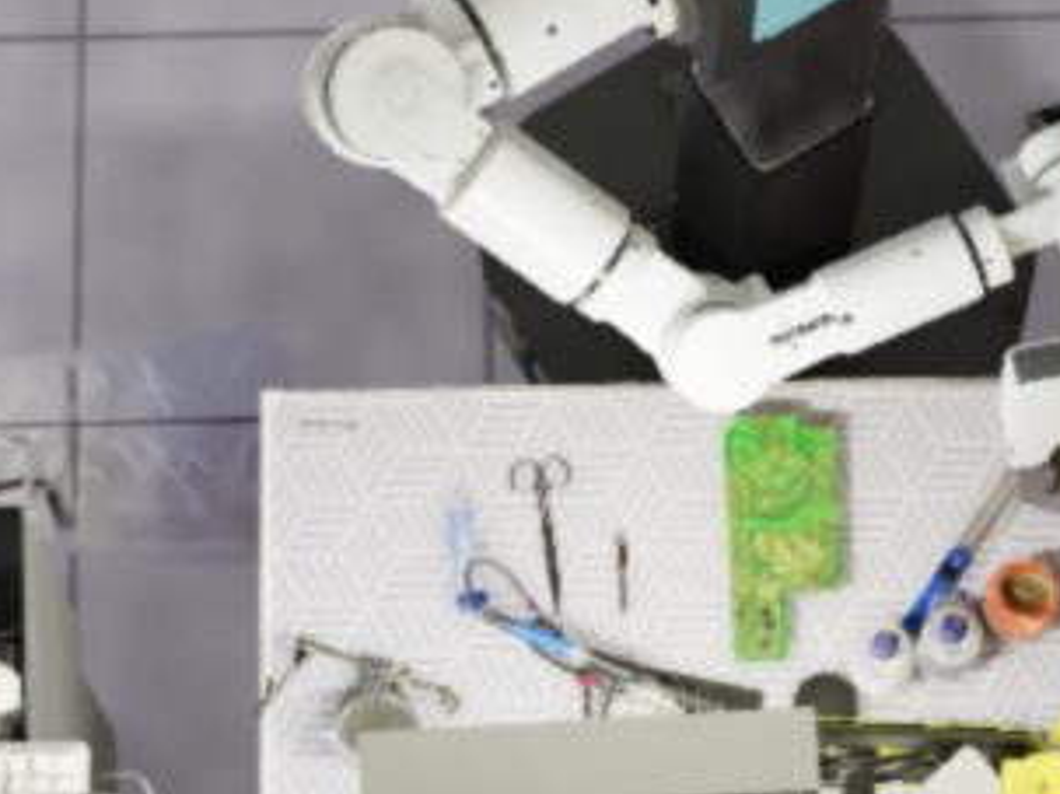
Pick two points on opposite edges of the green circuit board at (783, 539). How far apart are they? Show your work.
Real span ≈ 22.0 cm
Edges: (778, 416), (789, 660)
Apparent span = sqrt((789 - 778)^2 + (660 - 416)^2) = 244 px
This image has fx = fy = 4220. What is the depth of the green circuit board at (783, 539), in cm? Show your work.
Distance = focal length * real span / apparent span = 4220 * 22.0 / 244 = 380.5 cm
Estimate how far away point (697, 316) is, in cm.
341.5
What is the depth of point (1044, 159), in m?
3.416
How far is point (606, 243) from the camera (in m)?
3.414
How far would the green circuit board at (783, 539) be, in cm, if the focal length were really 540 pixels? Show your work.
Distance = focal length * real span / apparent span = 540 * 22.0 / 244 = 48.7 cm
